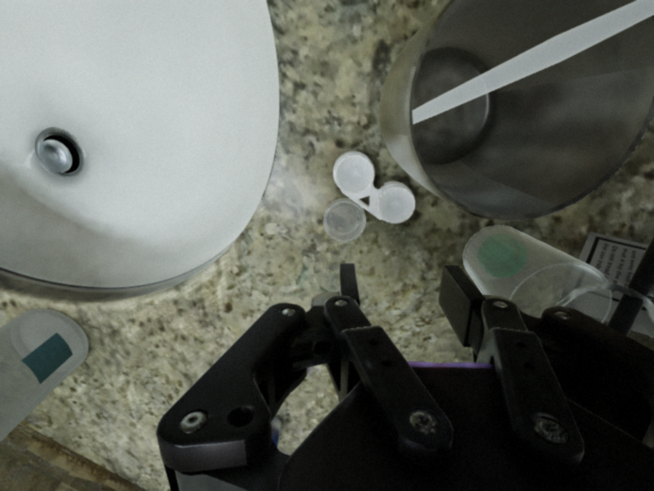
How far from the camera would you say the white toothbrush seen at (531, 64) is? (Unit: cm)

I'd estimate 12.5 cm.

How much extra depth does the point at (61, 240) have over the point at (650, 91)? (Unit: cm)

By about 24.6 cm.

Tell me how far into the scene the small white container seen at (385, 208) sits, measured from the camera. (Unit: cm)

That's 22.8 cm.

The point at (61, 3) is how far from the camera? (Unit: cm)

I'd say 32.6 cm.

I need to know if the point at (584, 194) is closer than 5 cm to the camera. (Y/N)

N

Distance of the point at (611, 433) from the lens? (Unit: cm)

Maybe 7.3 cm.

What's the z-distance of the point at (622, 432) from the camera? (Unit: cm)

7.3 cm.

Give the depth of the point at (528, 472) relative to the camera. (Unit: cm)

I'd estimate 6.5 cm.

